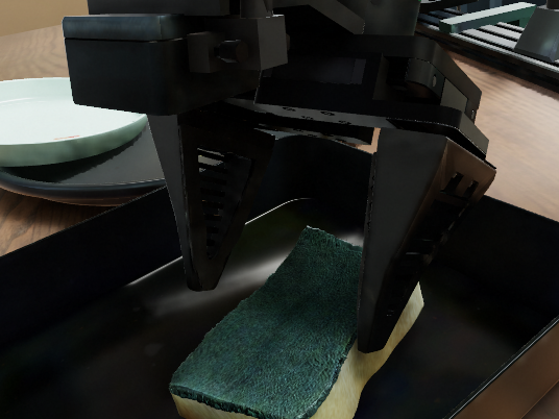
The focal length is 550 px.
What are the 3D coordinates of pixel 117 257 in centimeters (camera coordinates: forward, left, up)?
(27.4, 7.9, -2.3)

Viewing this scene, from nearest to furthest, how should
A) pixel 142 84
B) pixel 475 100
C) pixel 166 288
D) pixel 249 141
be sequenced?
pixel 142 84
pixel 475 100
pixel 249 141
pixel 166 288

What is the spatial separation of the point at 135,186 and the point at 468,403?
241mm

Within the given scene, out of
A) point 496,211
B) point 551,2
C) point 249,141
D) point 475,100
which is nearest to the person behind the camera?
point 475,100

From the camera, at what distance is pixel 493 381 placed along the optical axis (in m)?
0.150

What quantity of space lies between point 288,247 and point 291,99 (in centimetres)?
11.9

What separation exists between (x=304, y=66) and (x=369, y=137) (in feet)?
0.203

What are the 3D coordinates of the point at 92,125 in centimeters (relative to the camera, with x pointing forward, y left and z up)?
(47.7, 16.2, 7.4)

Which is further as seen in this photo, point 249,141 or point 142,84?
point 249,141

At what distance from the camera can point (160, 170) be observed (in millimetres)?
398

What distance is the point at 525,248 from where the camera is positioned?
21.7 centimetres

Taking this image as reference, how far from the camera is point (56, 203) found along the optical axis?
384 mm

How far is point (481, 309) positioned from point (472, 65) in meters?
0.341

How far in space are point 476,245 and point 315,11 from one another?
0.129 meters

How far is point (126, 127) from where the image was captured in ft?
1.397

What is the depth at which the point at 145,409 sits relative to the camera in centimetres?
21.0

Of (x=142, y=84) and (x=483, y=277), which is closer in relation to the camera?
(x=142, y=84)

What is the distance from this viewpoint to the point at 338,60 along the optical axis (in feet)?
0.558

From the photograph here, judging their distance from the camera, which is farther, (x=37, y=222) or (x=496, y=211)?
(x=37, y=222)

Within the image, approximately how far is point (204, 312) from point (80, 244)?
0.068 meters

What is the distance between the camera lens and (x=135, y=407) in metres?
0.211

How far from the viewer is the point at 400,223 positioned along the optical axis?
164 mm

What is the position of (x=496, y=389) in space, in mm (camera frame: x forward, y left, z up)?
(155, -60, -49)
